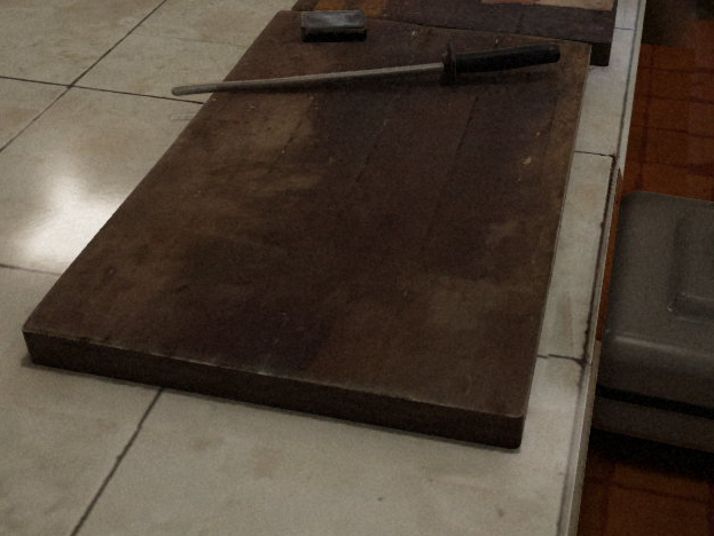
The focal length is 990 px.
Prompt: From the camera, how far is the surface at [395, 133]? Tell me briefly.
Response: About 102.2 cm from the camera.

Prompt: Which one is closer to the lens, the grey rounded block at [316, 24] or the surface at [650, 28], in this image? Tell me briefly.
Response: the grey rounded block at [316, 24]

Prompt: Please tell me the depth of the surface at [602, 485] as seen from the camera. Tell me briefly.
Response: Depth: 181.7 cm.

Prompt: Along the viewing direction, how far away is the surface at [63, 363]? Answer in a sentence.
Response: I'd say 81.0 cm.

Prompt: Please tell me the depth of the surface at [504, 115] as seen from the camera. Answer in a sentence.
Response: I'd say 104.1 cm.

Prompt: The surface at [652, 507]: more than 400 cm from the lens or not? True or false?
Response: False

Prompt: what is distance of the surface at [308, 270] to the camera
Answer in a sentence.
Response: The camera is 84.6 cm from the surface at [308, 270].

